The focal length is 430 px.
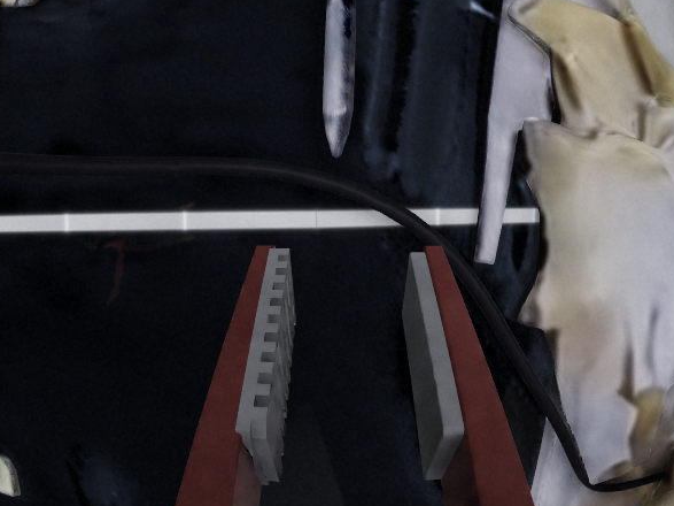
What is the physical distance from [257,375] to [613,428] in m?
0.214

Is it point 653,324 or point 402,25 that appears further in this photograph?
point 653,324

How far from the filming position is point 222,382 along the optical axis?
60 mm

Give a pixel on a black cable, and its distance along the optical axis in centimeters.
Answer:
(231, 166), 13.1 centimeters

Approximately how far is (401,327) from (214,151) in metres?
0.092

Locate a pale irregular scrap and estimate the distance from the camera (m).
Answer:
(524, 63), 0.153 m

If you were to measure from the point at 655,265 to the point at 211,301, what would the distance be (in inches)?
7.52

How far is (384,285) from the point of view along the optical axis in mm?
155

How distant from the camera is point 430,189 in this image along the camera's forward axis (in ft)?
0.507

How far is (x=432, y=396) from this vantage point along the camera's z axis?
6.2cm

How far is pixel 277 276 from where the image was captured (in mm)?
79

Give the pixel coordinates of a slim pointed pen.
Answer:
(335,119)

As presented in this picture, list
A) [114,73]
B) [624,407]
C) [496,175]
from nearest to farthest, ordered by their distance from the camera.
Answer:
[114,73] → [496,175] → [624,407]

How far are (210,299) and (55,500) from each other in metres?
0.122

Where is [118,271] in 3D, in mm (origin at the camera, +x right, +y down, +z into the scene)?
(-75, 7, 137)

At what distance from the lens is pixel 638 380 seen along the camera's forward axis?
0.550 ft

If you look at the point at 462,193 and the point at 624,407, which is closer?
the point at 462,193

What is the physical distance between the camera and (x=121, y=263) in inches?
5.39

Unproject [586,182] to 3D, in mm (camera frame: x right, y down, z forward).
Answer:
(94, -25, 143)

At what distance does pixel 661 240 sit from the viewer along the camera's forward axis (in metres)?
0.162
